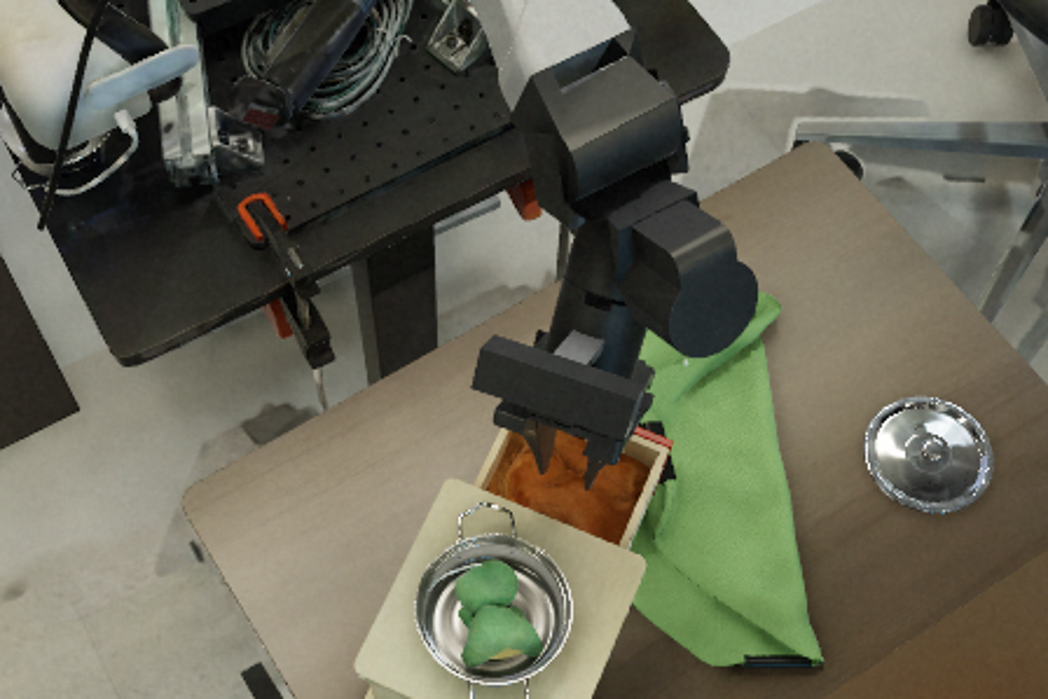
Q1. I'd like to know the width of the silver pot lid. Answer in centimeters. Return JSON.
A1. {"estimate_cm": 9.6}

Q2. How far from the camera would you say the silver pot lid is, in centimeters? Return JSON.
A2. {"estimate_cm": 99.0}

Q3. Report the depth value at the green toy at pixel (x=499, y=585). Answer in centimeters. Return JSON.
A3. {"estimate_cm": 80.3}

